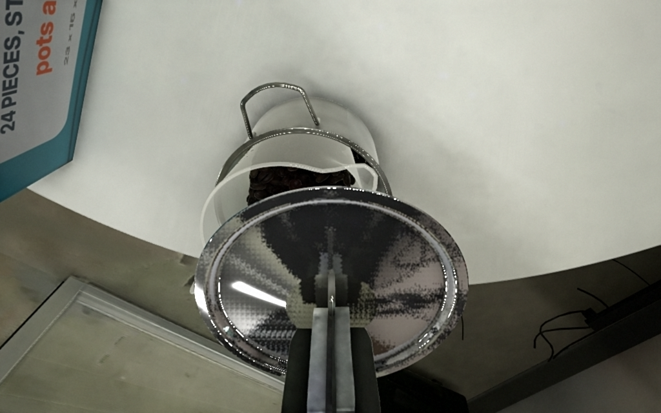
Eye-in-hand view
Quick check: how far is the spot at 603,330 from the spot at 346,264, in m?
Approx. 1.807 m.
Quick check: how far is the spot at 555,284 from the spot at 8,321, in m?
Approx. 2.269 m.
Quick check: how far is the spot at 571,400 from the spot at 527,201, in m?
Approx. 1.624 m.
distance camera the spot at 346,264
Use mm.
Approx. 114 mm.
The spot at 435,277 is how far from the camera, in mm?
Approx. 121 mm.
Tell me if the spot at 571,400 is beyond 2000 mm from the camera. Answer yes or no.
No.
